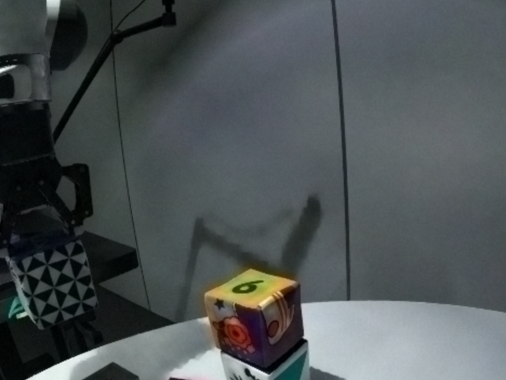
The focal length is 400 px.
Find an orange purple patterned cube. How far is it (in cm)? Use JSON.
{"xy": [253, 332], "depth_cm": 38.6}
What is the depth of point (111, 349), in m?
0.561
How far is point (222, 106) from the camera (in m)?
1.455
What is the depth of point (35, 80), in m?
0.328
